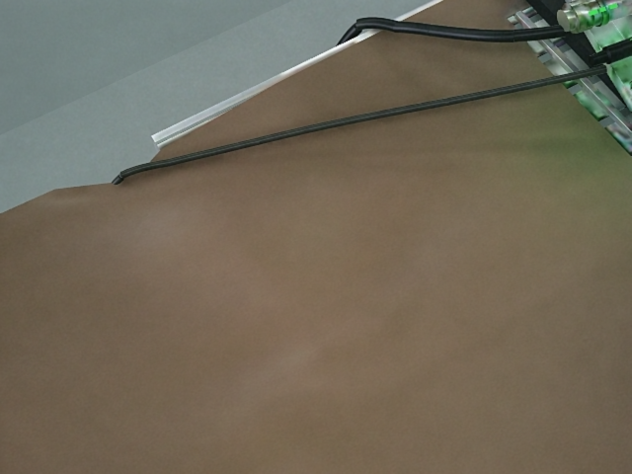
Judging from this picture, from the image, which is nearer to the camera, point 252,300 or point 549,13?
point 252,300

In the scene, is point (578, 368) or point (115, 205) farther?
point (115, 205)

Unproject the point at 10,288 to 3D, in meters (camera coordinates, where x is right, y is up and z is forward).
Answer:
(-0.230, -0.039, 0.686)

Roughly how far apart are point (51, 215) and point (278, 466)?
270 mm

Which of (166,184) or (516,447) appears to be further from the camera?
(166,184)

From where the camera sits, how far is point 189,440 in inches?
24.60

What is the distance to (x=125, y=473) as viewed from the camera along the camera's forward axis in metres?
0.616

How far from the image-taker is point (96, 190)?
727 mm

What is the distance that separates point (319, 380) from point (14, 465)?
0.216 meters

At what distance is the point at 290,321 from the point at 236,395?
0.067 m

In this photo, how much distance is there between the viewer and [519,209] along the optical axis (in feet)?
2.304

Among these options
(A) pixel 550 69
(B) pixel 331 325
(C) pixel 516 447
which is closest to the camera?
(C) pixel 516 447

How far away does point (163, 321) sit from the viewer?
2.193ft

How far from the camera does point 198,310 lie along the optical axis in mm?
672

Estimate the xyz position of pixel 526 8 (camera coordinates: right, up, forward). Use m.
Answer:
(0.185, 0.201, 0.801)

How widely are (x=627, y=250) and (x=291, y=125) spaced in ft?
0.919

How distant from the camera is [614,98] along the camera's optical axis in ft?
2.470

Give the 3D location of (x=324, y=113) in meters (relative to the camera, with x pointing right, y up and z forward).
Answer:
(0.007, 0.102, 0.754)

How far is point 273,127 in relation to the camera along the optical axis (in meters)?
0.748

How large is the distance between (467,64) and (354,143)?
12.5 cm

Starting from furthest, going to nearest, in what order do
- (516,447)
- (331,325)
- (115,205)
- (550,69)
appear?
(550,69)
(115,205)
(331,325)
(516,447)

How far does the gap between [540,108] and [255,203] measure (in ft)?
0.810

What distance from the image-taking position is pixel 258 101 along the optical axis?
76.2 cm
